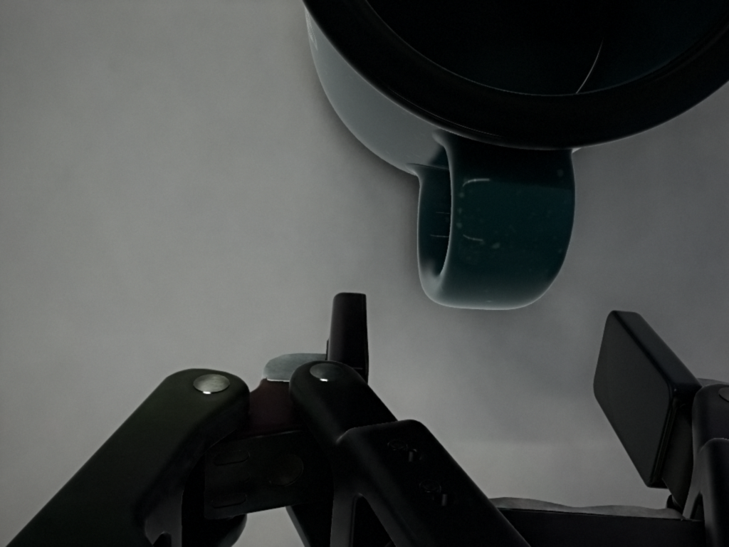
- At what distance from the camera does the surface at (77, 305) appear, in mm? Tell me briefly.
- Relative to the camera, the surface at (77, 305) sits at a depth of 224 millimeters.
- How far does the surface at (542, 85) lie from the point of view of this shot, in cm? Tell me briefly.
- The surface at (542, 85) appears at a camera distance of 21.6 centimeters.
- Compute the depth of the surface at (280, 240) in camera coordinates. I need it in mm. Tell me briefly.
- Measured from the camera, the surface at (280, 240) is 227 millimeters away.
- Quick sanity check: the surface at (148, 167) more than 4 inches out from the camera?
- Yes.
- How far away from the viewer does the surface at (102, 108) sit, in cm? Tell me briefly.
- Relative to the camera, the surface at (102, 108) sits at a depth of 22.5 centimeters.
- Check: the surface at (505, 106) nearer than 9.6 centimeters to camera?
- No.
